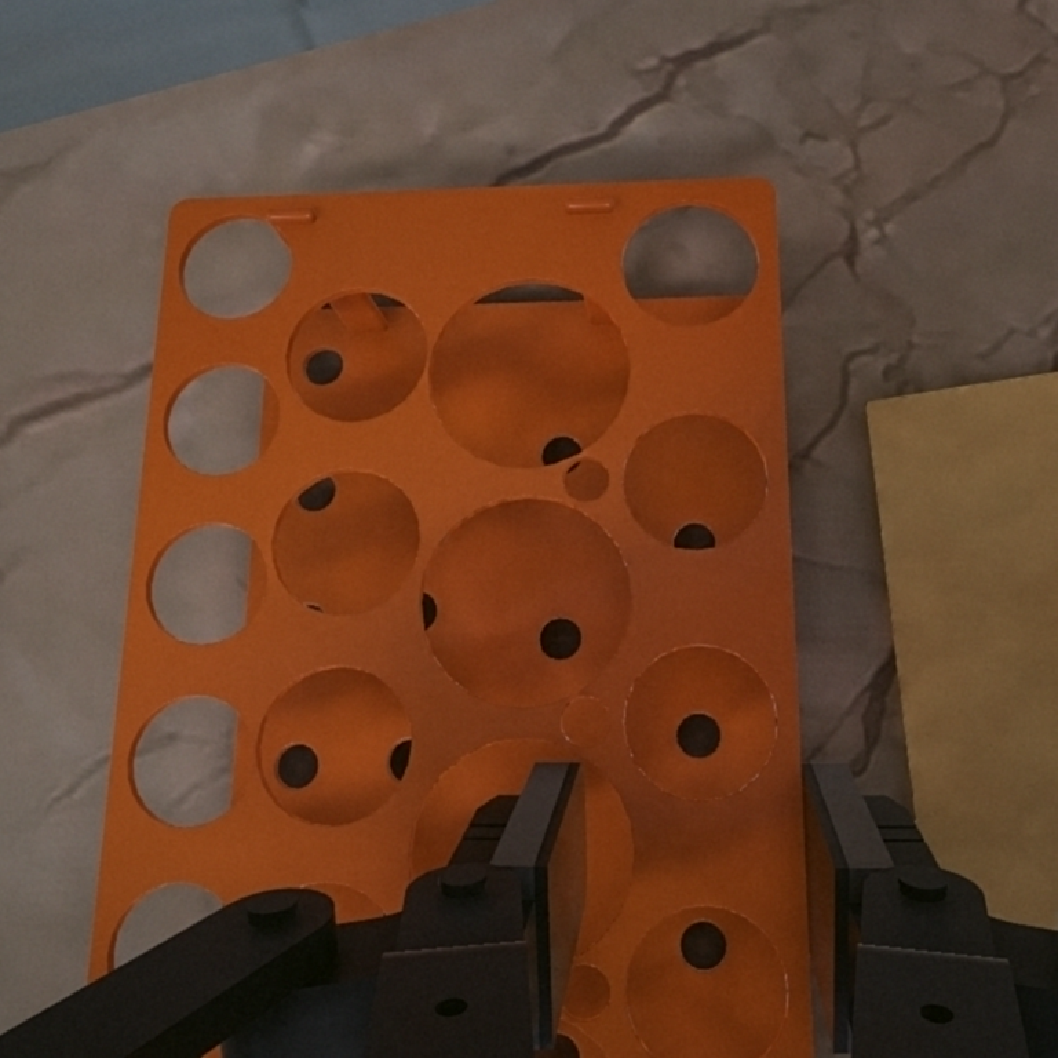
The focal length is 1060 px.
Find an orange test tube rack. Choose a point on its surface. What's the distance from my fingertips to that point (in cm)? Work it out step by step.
Where the fingertips would meet: at (690, 844), depth ≈ 14.8 cm
Orange test tube rack: at (412, 448), depth ≈ 16.0 cm
Ahead = object depth − fingertip depth = 16.0 − 14.8 = 1.2 cm
Right of the fingertips ≈ -4.1 cm
Down from the fingertips ≈ -5.6 cm
Straight-line distance = √(ahead² + right² + down²) = √(1.2² + (-4.1)² + (-5.6)²) = 7.0 cm
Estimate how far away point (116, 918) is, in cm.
14.6
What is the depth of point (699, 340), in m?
0.162
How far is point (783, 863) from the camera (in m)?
0.143
